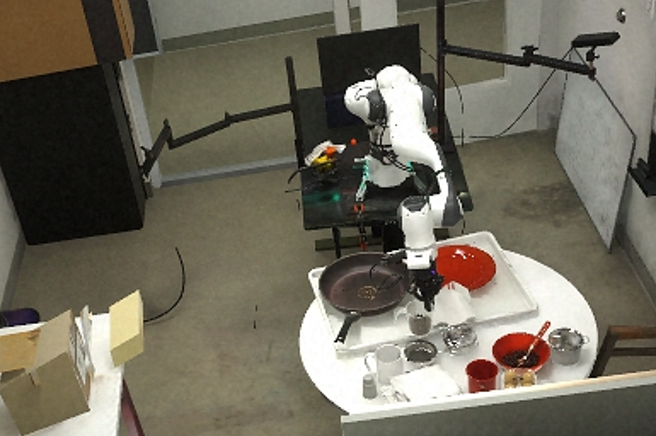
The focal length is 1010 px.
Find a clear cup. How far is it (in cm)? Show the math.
Location: (423, 322)
Edges: (393, 311), (432, 321)
Span in pixels = √((432 − 393)² + (321 − 311)²) = 40 px
Real span ≈ 11.7 cm
Distance = focal length × real span / span in pixels = 1010 × 11.7 / 40 = 295.4 cm
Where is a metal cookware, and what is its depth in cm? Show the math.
Location: (558, 339)
Edges: (548, 338), (584, 338)
Span in pixels = 584 − 548 = 36 px
Real span ≈ 10.0 cm
Distance = focal length × real span / span in pixels = 1010 × 10.0 / 36 = 280.6 cm
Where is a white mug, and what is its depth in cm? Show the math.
Location: (385, 361)
Edges: (375, 372), (401, 349)
Span in pixels = √((401 − 375)² + (372 − 349)²) = 35 px
Real span ≈ 10.5 cm
Distance = focal length × real span / span in pixels = 1010 × 10.5 / 35 = 303.0 cm
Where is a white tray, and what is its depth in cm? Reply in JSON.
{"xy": [486, 300], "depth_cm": 324.6}
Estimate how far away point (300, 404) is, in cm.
403.5
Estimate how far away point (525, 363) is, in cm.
296.5
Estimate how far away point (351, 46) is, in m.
3.915
